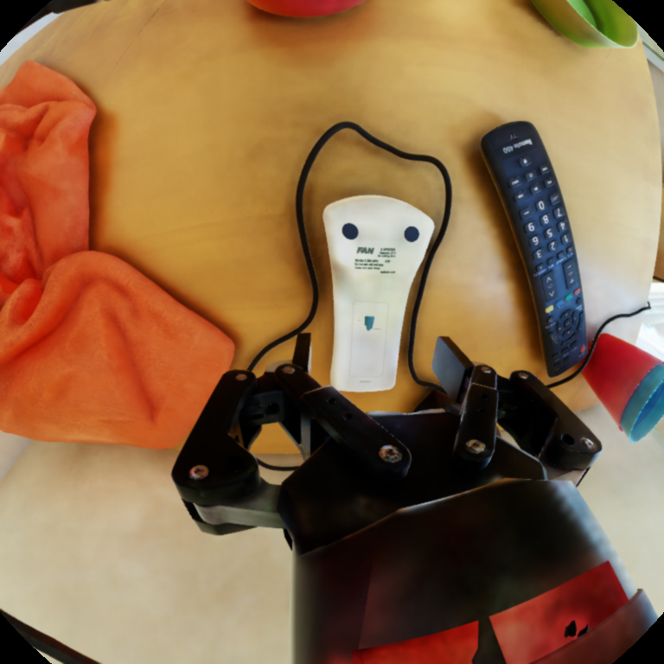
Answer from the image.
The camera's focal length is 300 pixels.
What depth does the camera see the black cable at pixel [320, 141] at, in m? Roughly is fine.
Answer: 0.13 m
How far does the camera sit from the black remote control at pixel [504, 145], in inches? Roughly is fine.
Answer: 6 in
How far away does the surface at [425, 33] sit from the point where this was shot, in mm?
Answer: 125 mm
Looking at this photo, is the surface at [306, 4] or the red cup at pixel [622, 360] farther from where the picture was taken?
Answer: the red cup at pixel [622, 360]
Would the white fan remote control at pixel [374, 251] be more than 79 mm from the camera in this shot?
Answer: yes
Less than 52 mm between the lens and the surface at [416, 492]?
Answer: no
